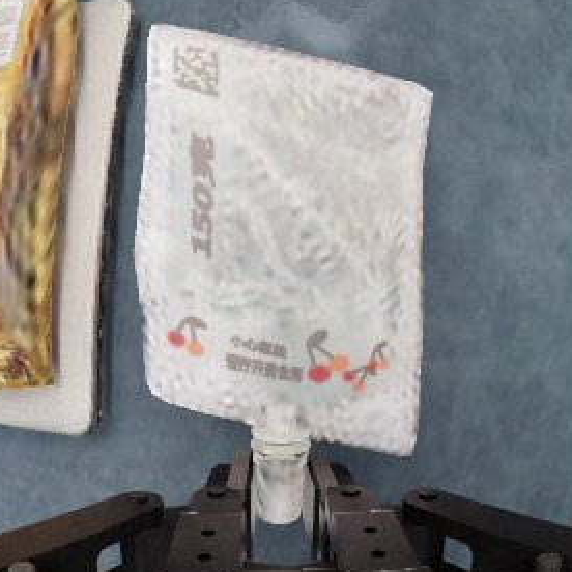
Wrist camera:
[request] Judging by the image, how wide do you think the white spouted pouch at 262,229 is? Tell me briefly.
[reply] Width-wise, the white spouted pouch at 262,229 comes in at 8.5 cm.
